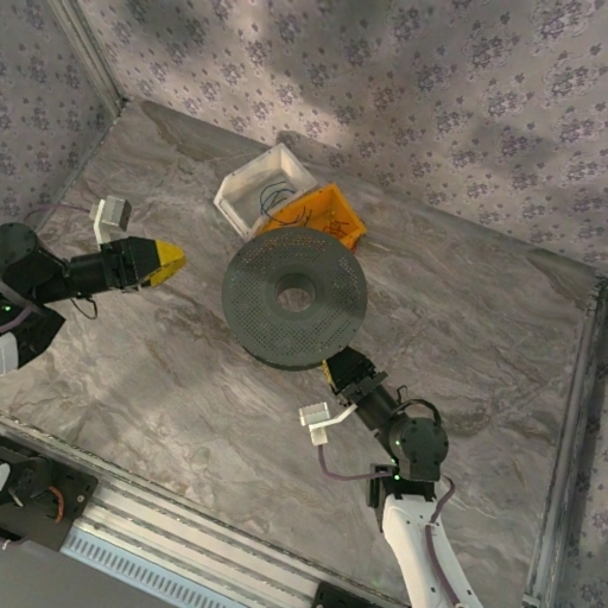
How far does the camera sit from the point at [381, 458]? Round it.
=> 71 cm
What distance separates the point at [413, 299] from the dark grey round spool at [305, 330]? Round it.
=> 36 cm
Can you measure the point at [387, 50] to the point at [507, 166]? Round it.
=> 29 cm
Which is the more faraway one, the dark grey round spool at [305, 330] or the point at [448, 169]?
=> the point at [448, 169]
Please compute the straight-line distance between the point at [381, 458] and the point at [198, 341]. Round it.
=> 41 cm
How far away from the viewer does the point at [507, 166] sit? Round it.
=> 69 cm
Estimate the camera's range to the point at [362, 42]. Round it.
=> 58 cm
